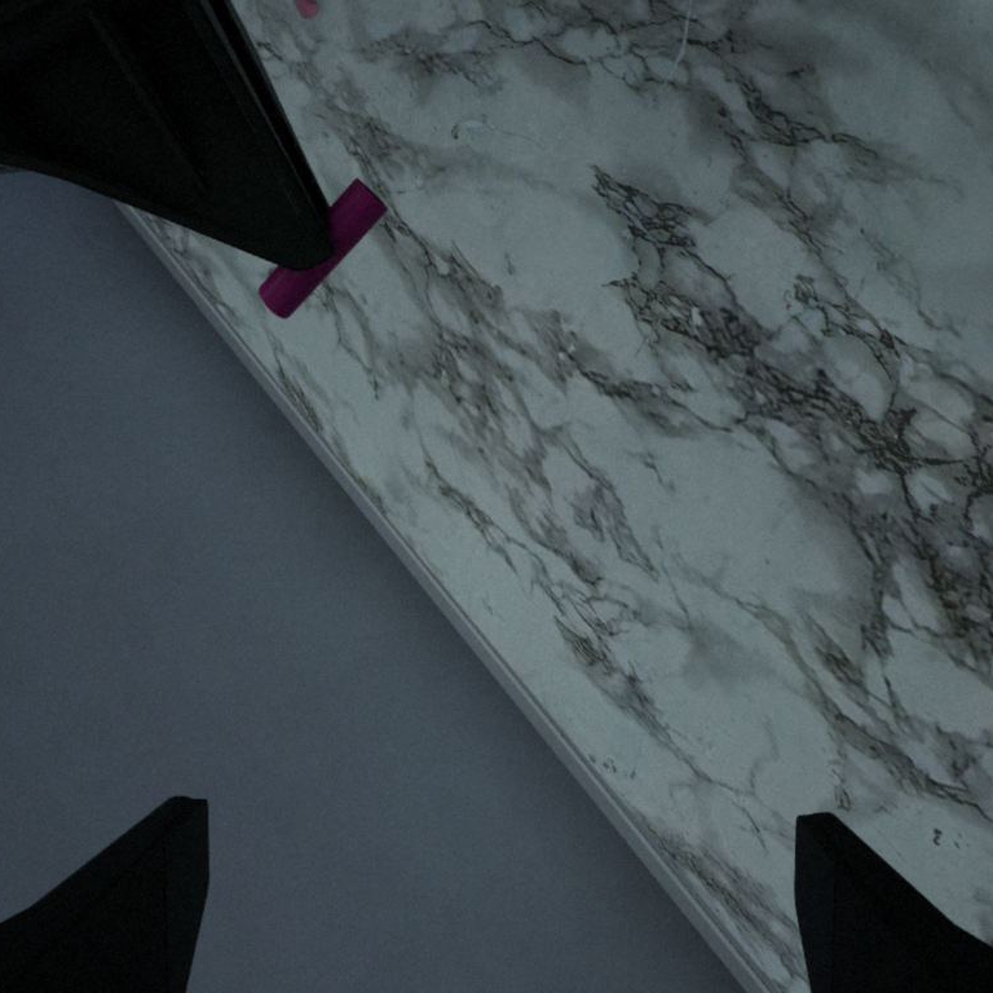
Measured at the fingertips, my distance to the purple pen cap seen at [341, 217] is 195 millimetres.
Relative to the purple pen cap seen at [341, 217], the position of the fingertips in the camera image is lower.
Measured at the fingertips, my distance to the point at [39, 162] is 215 millimetres.
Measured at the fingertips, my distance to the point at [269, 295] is 193 millimetres.
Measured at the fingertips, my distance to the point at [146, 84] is 215 millimetres.
